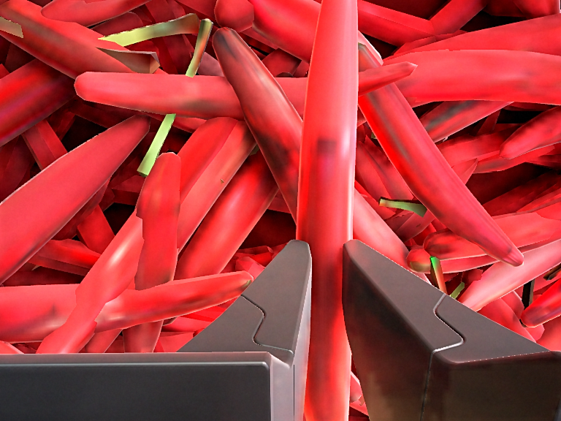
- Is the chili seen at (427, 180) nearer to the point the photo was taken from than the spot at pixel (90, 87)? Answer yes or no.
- no
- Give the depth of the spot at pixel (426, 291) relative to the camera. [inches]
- Maybe 3.0 inches.
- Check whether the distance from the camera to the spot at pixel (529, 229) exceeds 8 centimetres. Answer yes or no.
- yes
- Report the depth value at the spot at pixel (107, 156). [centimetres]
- I'd estimate 13.8 centimetres.
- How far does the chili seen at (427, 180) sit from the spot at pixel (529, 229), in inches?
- I'd say 2.1 inches.
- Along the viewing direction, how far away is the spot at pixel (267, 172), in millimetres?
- Depth: 158 millimetres.
